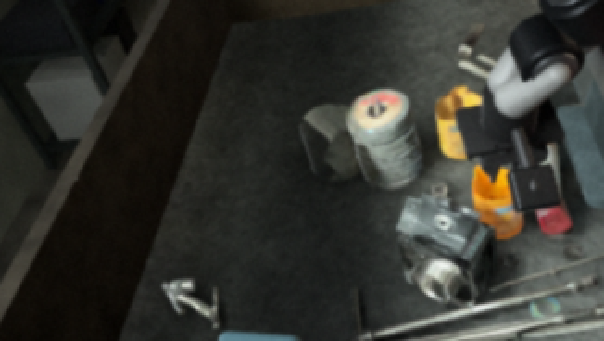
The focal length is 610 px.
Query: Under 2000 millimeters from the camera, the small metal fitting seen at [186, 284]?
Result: yes
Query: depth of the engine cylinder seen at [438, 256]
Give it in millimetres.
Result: 703 millimeters
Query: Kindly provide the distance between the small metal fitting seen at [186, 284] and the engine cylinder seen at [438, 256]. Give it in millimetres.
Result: 355 millimeters
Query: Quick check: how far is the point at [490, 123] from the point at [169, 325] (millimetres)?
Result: 498 millimeters
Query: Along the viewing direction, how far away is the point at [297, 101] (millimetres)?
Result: 1146 millimeters
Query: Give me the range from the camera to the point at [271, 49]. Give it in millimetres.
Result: 1298 millimeters
